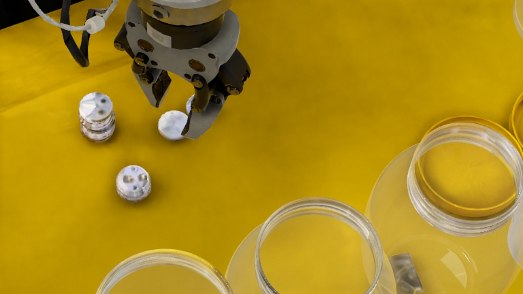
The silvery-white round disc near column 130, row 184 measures 1.0 inches across.
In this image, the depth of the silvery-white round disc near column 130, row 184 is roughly 43.5 inches.
